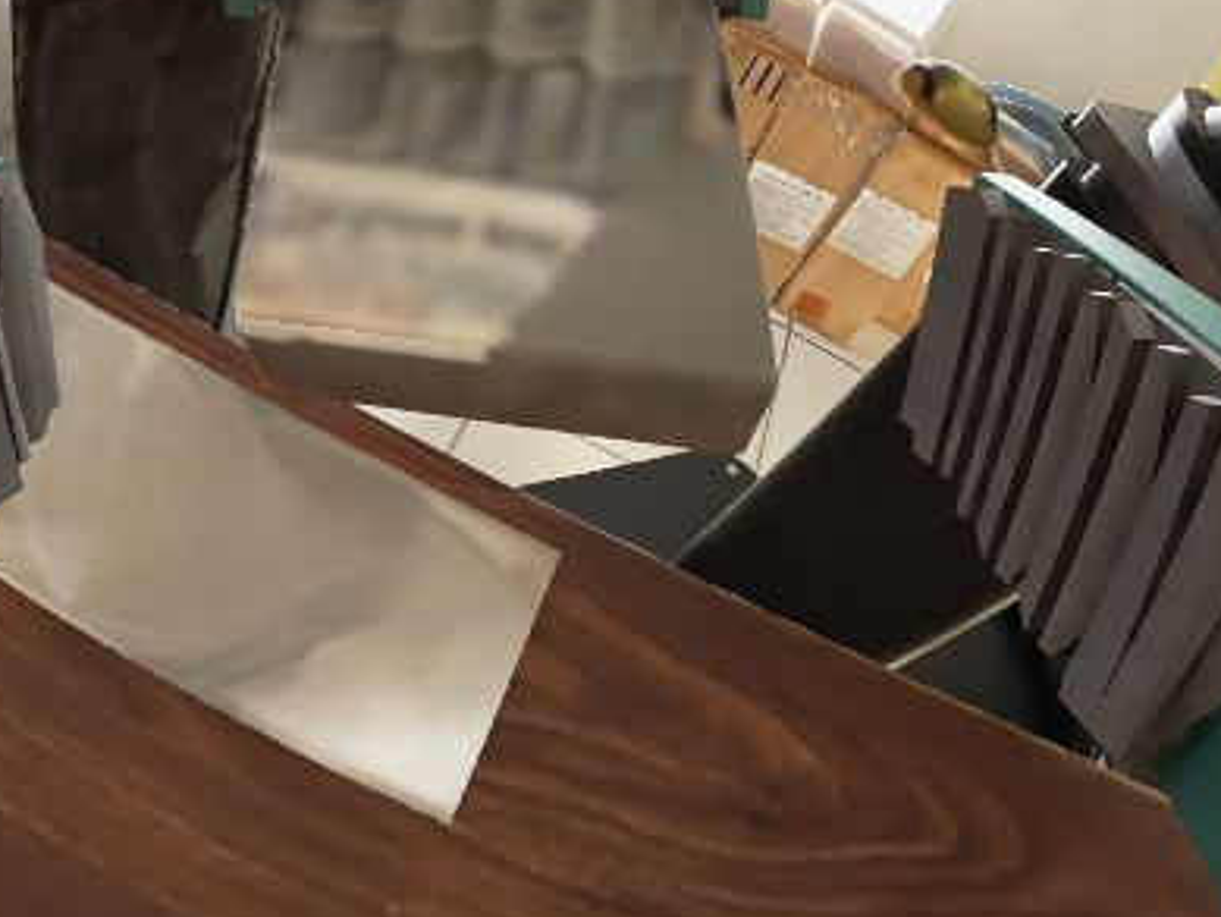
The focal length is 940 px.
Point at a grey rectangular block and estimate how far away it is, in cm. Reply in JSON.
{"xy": [554, 108], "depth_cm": 10.6}
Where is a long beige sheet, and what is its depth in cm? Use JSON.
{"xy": [393, 686], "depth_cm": 26.9}
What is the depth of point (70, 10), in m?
0.347
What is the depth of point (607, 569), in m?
0.315
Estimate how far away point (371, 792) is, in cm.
25.0
